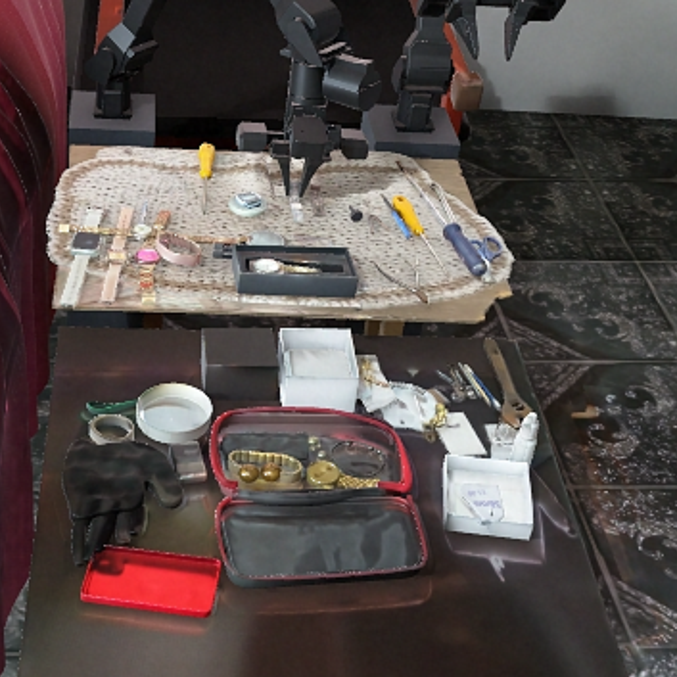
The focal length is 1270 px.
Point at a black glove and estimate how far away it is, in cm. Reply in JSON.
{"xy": [98, 488], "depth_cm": 146.1}
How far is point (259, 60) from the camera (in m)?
2.698
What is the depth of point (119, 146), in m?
2.008
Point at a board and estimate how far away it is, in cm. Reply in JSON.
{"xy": [474, 307], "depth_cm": 170.0}
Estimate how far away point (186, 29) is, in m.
2.804
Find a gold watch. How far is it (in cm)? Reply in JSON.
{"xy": [313, 474], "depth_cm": 149.2}
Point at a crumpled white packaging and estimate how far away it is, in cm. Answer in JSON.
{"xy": [413, 399], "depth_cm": 162.0}
